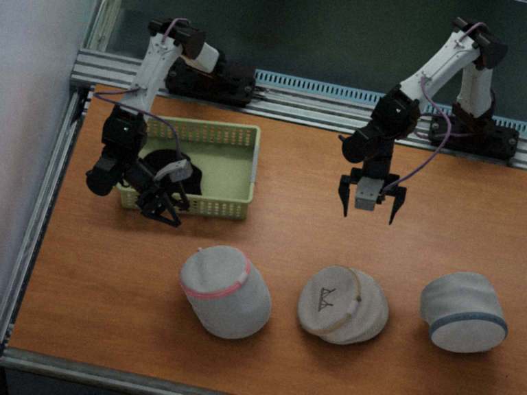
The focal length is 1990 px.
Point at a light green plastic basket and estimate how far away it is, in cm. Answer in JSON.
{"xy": [236, 184], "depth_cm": 441.7}
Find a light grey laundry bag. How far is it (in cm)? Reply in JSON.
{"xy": [229, 306], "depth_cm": 412.2}
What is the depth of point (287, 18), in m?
4.687
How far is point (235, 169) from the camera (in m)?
4.439
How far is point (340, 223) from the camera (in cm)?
437.2
